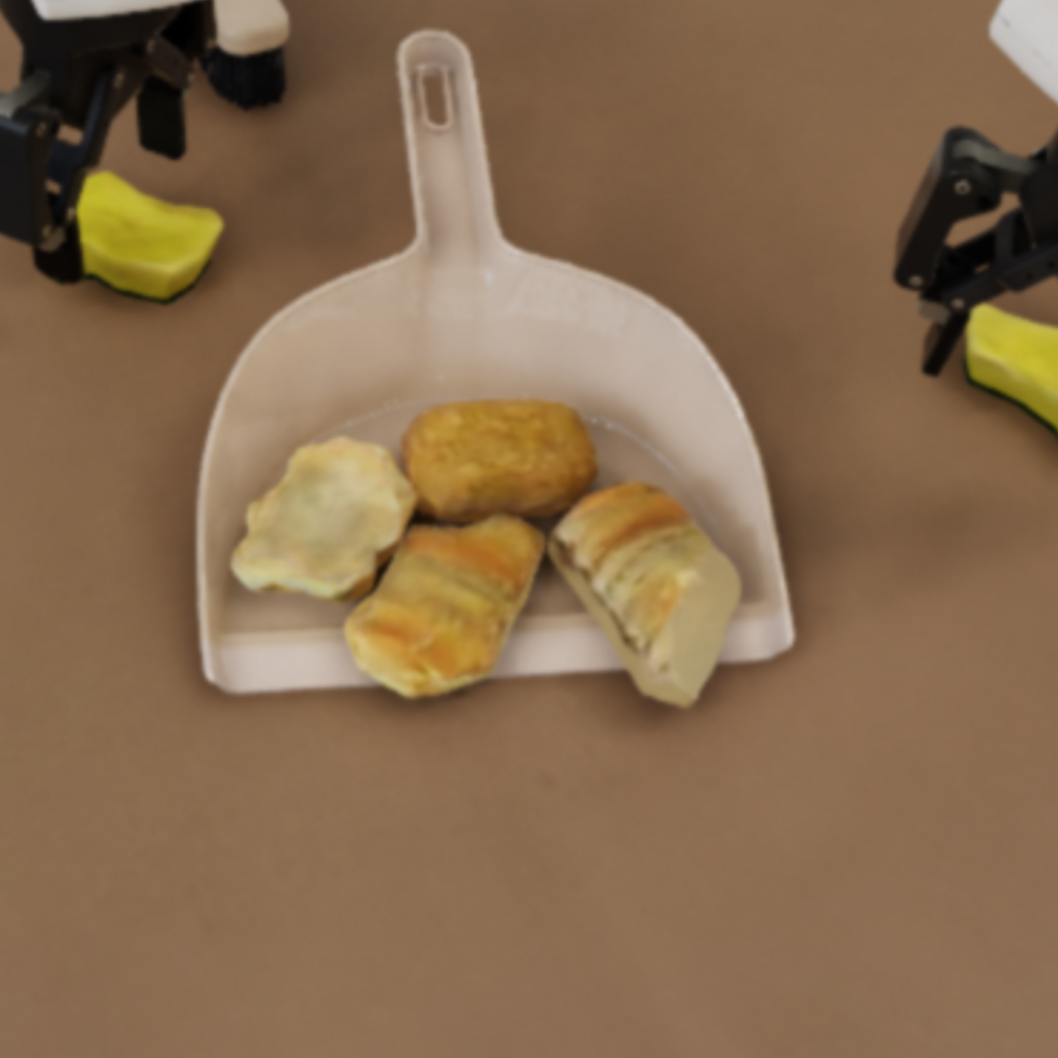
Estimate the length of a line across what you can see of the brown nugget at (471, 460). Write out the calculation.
Real size ≈ 8.0 cm
Edge pixels: (399, 460), (598, 460)
Apparent size = 598 - 399 = 199 px
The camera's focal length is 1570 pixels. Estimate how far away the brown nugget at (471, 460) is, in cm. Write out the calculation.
Distance from the camera = focal length * real size / apparent size = 1570 * 8.0 / 199 = 63.1 cm
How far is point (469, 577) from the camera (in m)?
0.591
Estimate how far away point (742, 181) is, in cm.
79.1
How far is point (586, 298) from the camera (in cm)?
65.8
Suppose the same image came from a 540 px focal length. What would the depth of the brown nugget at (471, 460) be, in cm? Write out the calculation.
Distance from the camera = focal length * real size / apparent size = 540 * 8.0 / 199 = 21.7 cm
